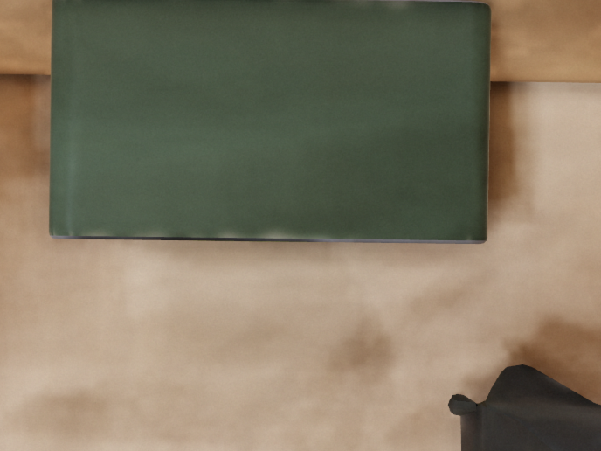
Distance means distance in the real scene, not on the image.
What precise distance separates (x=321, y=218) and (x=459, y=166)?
0.041 ft

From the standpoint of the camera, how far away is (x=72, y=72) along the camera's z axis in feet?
0.226

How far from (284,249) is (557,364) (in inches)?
1.50

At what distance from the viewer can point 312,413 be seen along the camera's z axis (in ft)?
0.355

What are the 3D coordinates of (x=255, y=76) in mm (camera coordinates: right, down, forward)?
(-4, -12, 70)

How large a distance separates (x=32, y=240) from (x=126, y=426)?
0.026 metres

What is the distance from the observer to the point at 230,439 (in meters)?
0.107

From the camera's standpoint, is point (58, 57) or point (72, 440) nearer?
point (58, 57)

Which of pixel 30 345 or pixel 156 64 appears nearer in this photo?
pixel 156 64

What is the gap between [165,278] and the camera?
10.6 cm

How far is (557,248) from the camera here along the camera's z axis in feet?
0.366

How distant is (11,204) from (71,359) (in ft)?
0.070

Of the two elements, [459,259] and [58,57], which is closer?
[58,57]

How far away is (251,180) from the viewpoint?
7.0 centimetres

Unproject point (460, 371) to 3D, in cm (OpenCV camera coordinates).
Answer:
(2.0, 1.9, 11.0)

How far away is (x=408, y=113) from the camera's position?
7.2cm

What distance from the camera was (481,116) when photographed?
0.239 feet

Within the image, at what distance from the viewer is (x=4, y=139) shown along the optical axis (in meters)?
0.105

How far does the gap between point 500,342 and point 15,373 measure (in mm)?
62

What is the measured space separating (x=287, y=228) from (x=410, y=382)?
0.151ft

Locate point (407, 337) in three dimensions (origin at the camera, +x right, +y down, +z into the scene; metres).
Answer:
(0.014, 0.014, 0.109)
